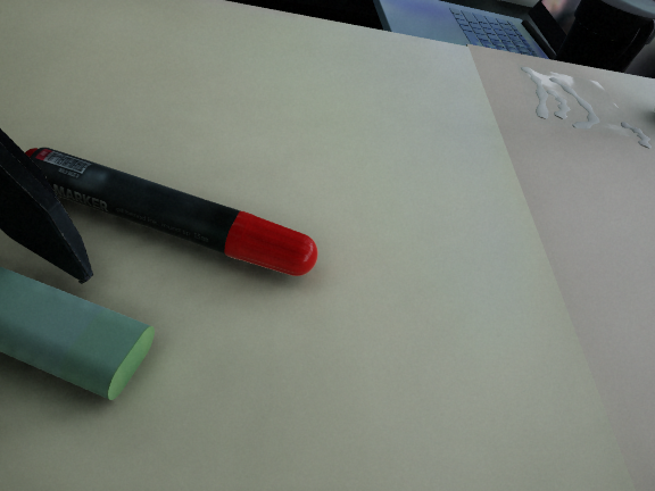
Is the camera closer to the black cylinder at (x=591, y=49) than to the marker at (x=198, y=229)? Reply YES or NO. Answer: NO
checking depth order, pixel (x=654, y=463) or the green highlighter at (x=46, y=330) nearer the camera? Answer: green highlighter at (x=46, y=330)
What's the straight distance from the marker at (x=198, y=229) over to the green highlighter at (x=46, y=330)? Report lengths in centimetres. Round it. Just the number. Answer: 7
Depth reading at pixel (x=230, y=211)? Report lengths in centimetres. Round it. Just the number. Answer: 20
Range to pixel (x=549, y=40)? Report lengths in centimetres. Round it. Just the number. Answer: 78
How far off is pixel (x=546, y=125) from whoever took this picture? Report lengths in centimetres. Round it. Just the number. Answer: 34
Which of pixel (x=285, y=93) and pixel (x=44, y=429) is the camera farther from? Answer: pixel (x=285, y=93)
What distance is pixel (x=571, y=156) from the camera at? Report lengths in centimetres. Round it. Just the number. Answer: 32
